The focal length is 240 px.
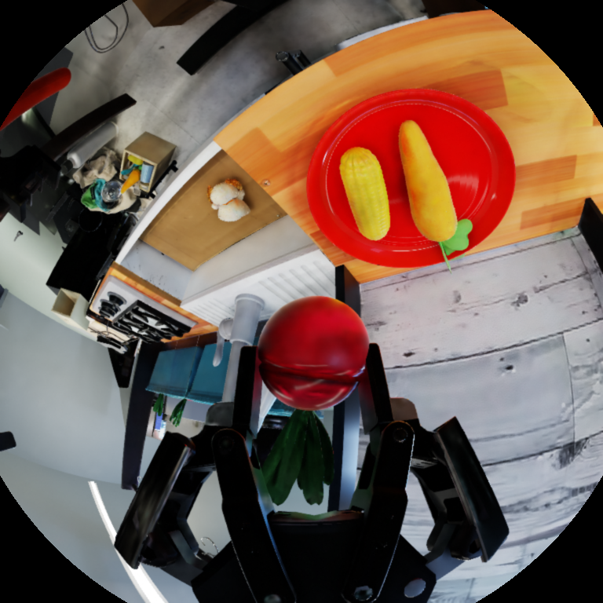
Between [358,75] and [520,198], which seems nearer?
[358,75]

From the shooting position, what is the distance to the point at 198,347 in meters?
0.493

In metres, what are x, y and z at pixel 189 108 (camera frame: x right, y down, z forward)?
(-0.349, -0.601, 0.520)

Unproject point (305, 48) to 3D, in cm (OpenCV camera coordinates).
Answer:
(1.1, -65.4, 37.1)

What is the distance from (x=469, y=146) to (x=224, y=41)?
658 mm

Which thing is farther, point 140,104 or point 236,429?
point 140,104

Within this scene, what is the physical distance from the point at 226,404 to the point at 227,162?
28.6 centimetres

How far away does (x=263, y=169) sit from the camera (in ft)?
0.590

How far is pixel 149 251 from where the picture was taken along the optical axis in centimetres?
39.8

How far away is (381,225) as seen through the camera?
182 millimetres

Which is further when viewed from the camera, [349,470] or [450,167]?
[349,470]

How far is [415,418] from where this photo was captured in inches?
3.12

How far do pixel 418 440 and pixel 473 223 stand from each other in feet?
0.712

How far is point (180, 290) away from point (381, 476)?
47.9 centimetres

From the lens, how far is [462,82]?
3.39 inches

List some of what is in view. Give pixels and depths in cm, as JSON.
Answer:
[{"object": "yellow corn", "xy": [367, 191], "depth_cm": 15.1}, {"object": "red radish", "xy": [292, 367], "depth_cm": 9.0}, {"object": "small white toy", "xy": [225, 195], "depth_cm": 27.4}, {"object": "yellow carrot", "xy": [433, 207], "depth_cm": 14.9}]

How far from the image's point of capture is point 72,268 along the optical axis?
71.4 centimetres

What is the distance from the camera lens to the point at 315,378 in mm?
87
